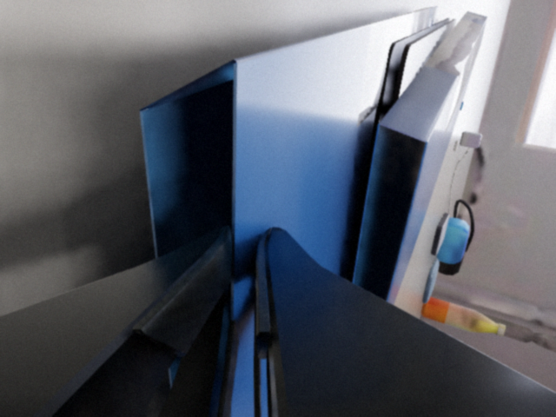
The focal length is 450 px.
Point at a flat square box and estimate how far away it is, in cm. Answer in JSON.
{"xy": [439, 237], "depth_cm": 103.4}
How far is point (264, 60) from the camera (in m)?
0.076
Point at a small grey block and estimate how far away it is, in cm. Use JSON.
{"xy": [474, 142], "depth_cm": 104.9}
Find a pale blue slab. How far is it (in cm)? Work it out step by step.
Position in the image: (433, 274)
Endpoints: (425, 303), (436, 258)
Span in the image = √((436 − 425)² + (303 − 258)²) = 46 px
Physical span ≈ 12.7 cm
Distance from the camera = focal length × physical span ÷ span in the image = 450 × 12.7 ÷ 46 = 124.2 cm
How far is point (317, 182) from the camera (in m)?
0.126
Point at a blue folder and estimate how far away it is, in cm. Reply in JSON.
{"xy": [403, 167], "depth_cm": 25.0}
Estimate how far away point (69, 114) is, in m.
0.092
